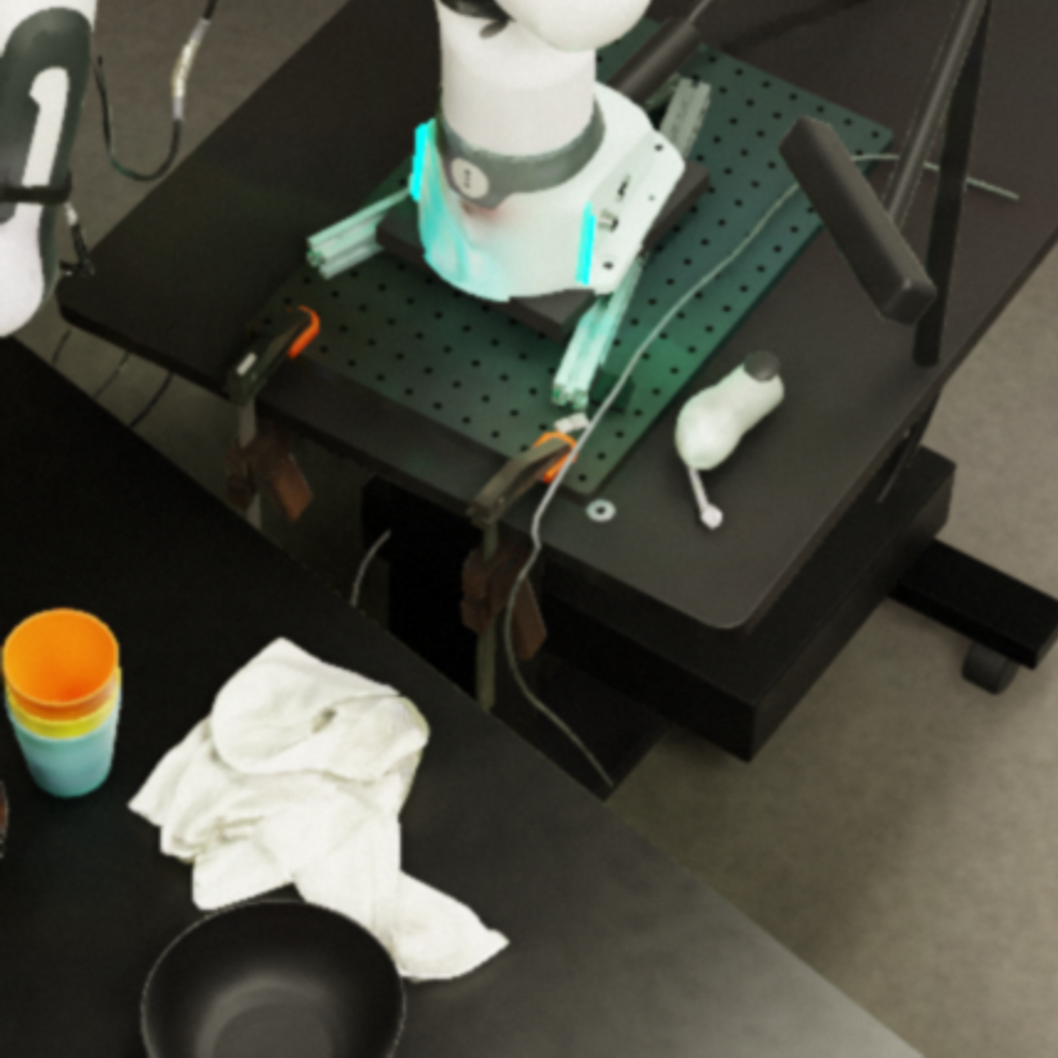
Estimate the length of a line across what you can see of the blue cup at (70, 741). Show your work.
True span ≈ 6.3 cm
Opposite edges: (19, 745), (113, 739)
Span in pixels = √((113 − 19)² + (745 − 739)²) = 94 px
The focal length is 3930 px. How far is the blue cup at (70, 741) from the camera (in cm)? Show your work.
Depth = focal length × true span ÷ span in pixels = 3930 × 6.3 ÷ 94 = 263.4 cm
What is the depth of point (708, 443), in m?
2.865
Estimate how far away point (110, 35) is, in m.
4.304
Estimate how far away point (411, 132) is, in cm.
311.2
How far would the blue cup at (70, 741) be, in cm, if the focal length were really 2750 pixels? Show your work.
Depth = focal length × true span ÷ span in pixels = 2750 × 6.3 ÷ 94 = 184.3 cm
